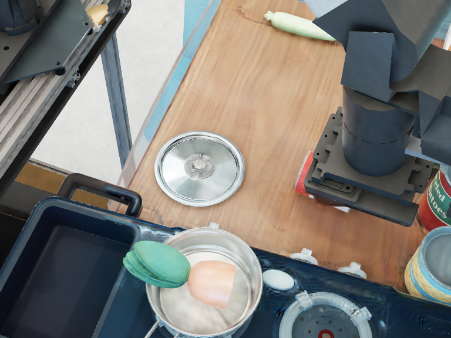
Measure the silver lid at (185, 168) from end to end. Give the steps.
Actual size ≈ 9.9 cm
Edges: (153, 168), (244, 168)
Apparent size = 244 − 153 = 91 px
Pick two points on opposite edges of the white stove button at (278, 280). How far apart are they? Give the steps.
Actual size ≈ 1.8 cm
Edges: (278, 270), (278, 289)
Apparent size = 289 − 270 = 19 px
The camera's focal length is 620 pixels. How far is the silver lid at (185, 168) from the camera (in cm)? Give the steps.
Depth = focal length × actual size ÷ apparent size = 620 × 9.9 ÷ 91 = 67.5 cm
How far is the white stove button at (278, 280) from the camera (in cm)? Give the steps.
Depth = focal length × actual size ÷ apparent size = 620 × 1.8 ÷ 19 = 58.7 cm
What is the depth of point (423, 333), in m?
0.540
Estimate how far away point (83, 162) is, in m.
1.500
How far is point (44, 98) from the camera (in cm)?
68.8
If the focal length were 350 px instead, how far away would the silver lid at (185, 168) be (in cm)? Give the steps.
Depth = focal length × actual size ÷ apparent size = 350 × 9.9 ÷ 91 = 38.1 cm
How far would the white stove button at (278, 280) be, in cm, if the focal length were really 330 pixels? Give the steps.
Depth = focal length × actual size ÷ apparent size = 330 × 1.8 ÷ 19 = 31.3 cm
